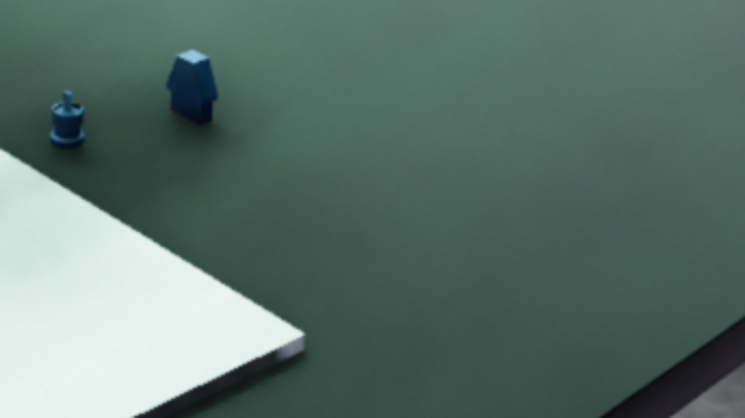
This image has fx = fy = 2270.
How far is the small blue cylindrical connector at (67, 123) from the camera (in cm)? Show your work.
True size ≈ 2.3 cm
Endpoints: (67, 90), (67, 149)
Apparent size = 149 − 90 = 59 px
Distance from the camera = focal length × true size ÷ apparent size = 2270 × 2.3 ÷ 59 = 88.5 cm
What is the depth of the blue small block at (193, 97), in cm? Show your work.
True size ≈ 3.1 cm
Endpoints: (185, 52), (199, 125)
Apparent size = √((199 − 185)² + (125 − 52)²) = 74 px
Distance from the camera = focal length × true size ÷ apparent size = 2270 × 3.1 ÷ 74 = 95.1 cm
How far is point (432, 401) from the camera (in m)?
0.752
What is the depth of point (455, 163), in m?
0.908
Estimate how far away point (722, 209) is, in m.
0.887
